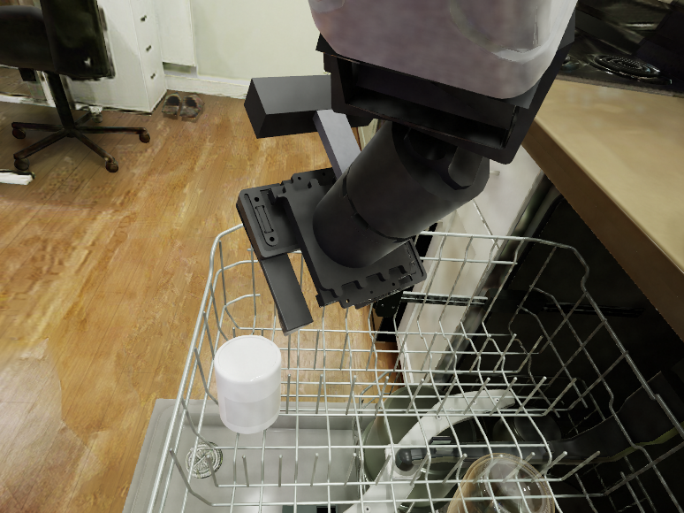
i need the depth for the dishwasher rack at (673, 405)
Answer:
439 millimeters.
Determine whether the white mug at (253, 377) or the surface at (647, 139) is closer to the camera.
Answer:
Pretty sure it's the white mug at (253, 377).
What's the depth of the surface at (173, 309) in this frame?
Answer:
Somewhere near 1391 millimeters.
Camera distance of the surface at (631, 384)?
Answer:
About 967 millimeters from the camera.
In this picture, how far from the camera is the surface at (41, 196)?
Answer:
The surface at (41, 196) sits about 1767 millimeters away.
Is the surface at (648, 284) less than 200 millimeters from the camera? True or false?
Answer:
False.
